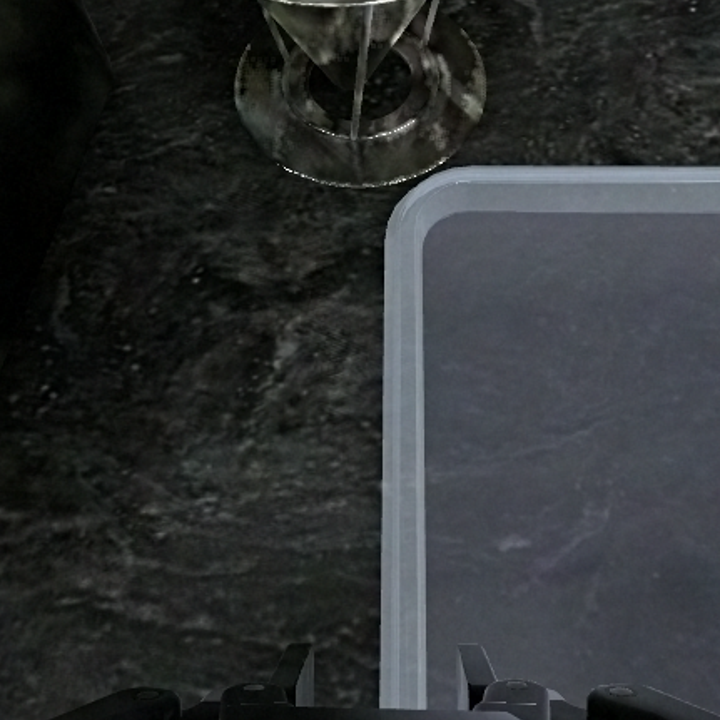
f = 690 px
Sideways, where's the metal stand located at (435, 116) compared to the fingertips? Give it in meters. right by 0.019 m
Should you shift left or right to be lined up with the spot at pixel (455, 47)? right
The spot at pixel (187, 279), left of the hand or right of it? left
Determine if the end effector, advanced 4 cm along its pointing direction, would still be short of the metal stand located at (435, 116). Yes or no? yes
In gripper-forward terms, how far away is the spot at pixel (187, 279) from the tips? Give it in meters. 0.055 m
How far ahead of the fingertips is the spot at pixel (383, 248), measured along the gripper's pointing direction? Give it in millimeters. 58 mm
